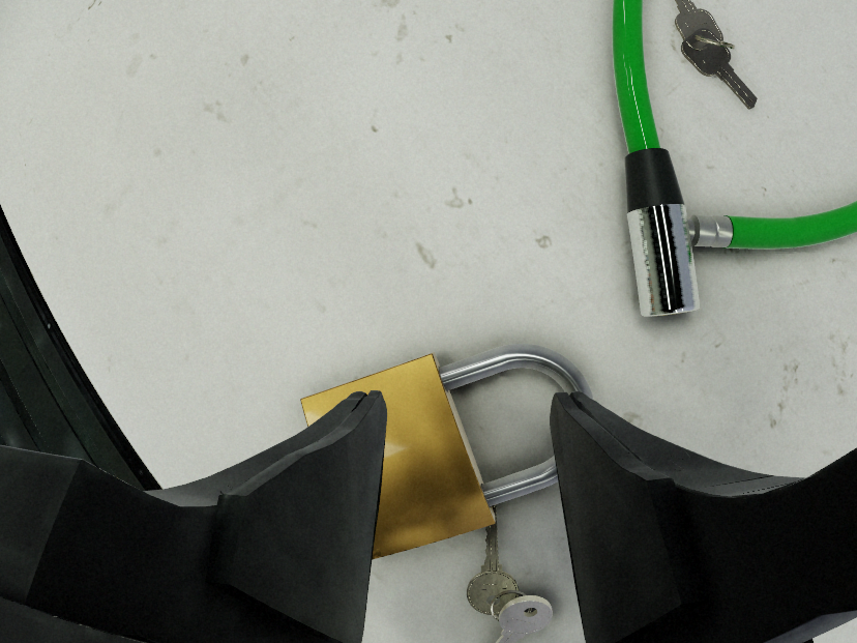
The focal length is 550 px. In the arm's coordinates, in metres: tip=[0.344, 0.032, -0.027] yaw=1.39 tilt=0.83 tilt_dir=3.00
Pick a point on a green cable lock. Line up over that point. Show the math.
Green cable lock: pixel (669, 266)
Going straight down, the gripper lands at: (471, 365)
Gap right in the picture ≈ 0.070 m
Gap up in the picture ≈ 0.033 m
Picture right, in the arm's axes = (cos(yaw), sin(yaw)) = (cos(1.39), sin(1.39)) = (0.180, 0.984)
Picture up, in the arm's axes = (-sin(yaw), cos(yaw)) = (-0.984, 0.180)
Move = gap right * picture right + gap up * picture up = 0.070 * (0.180, 0.984) + 0.033 * (-0.984, 0.180) = (-0.020, 0.075) m
Goal = tip + move = (0.344, 0.032) + (-0.020, 0.075) = (0.324, 0.107) m
Distance to move = sqrt((-0.020)^2 + 0.075^2) = 0.078 m
Already lined up (within 0.02 m)? 0.078 >= 0.02, so no
